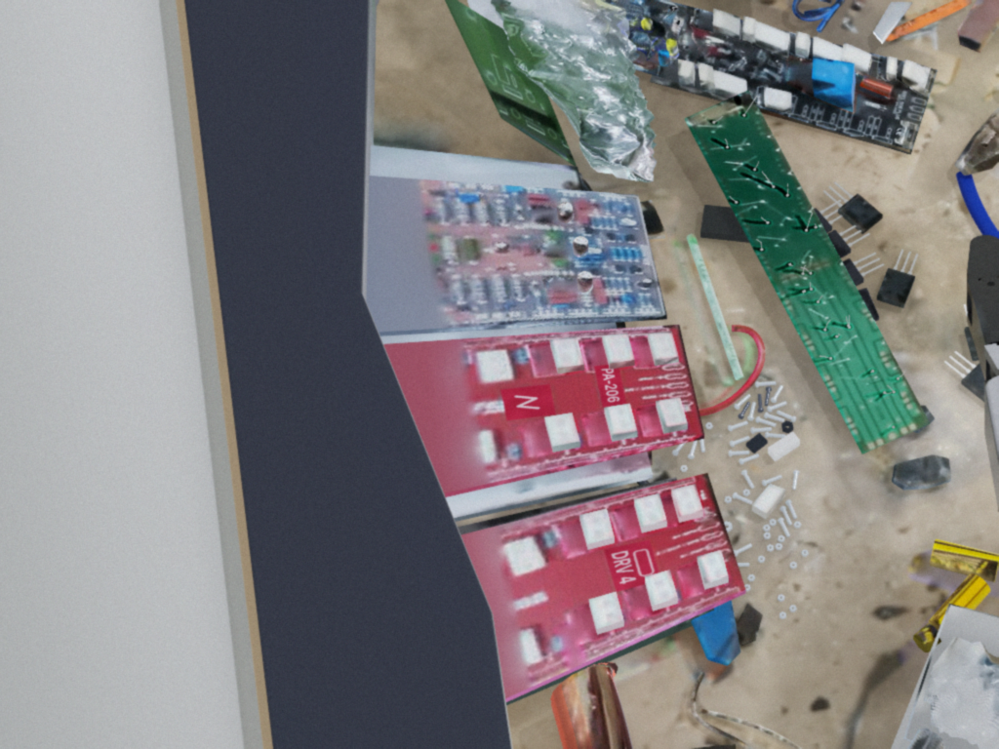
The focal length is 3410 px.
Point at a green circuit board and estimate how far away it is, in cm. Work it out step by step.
Location: (874, 384)
Edge pixels: (774, 288), (838, 254)
Span in the image = √((838 - 774)² + (288 - 254)²) = 72 px
True span ≈ 5.2 cm
Distance = focal length · true span / span in the image = 3410 · 5.2 / 72 = 246.3 cm
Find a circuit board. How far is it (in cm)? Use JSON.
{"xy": [443, 277], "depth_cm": 241.9}
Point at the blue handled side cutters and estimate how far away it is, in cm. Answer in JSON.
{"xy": [981, 224], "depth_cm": 244.6}
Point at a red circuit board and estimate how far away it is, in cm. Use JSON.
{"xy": [557, 581], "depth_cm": 228.2}
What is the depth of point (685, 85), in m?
2.519
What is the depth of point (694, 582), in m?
2.277
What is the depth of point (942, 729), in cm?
220.0
